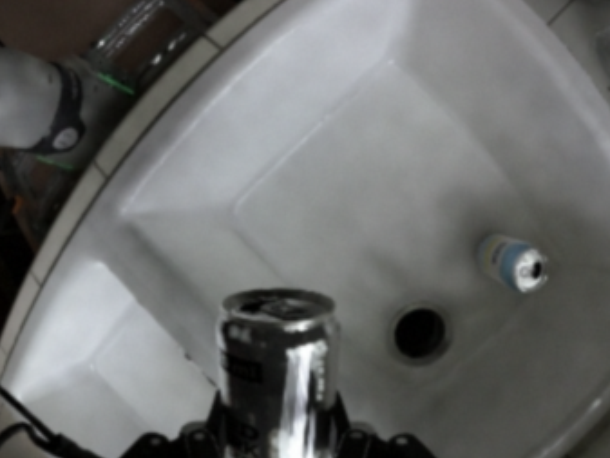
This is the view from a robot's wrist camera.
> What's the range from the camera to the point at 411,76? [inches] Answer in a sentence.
The camera is 17.9 inches from the point at 411,76.
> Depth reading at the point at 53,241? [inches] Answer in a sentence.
It's roughly 10.5 inches from the lens.
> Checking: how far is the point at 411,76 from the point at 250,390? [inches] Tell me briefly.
Somewhere around 19.3 inches.
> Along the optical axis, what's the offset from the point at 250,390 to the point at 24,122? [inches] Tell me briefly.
4.8 inches more distance.
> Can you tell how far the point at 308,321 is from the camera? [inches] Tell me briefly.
Depth: 4.7 inches.
